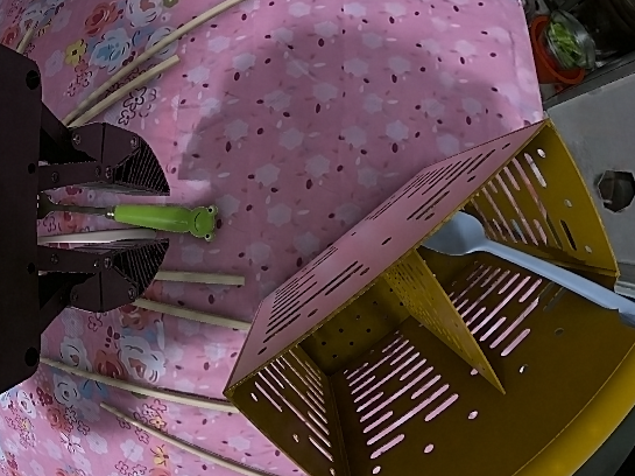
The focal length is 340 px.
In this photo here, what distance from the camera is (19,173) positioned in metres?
0.054

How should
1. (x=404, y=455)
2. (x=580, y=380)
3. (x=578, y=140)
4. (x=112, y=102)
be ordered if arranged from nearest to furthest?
(x=580, y=380), (x=404, y=455), (x=112, y=102), (x=578, y=140)

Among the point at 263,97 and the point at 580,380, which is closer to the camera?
the point at 580,380

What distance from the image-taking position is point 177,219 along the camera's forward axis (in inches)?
8.21

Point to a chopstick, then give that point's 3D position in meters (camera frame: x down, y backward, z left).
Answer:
(211, 457), at (0.181, -0.225, 0.083)

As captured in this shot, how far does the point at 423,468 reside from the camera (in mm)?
103

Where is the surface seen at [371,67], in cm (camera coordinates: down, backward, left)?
(-12.5, -22.3, -4.2)

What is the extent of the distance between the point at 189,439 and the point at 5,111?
0.884ft

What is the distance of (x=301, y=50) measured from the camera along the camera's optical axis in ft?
0.720

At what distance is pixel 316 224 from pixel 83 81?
0.741ft

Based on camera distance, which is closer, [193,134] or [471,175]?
[471,175]

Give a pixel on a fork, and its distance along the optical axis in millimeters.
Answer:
(177, 222), 209 millimeters

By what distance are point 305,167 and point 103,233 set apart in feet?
0.507

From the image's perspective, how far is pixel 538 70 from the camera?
82.5cm

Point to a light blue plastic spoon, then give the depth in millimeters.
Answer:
(472, 232), 179 millimeters

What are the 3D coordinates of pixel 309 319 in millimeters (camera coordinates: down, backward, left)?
(27, -109, 2)

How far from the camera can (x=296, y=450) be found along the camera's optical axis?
10.6 cm

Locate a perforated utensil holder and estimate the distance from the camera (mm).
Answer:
(549, 439), 76 mm

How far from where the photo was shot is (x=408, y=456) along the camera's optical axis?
11.4 centimetres

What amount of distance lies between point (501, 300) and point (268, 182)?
0.534 feet

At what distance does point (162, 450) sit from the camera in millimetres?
227
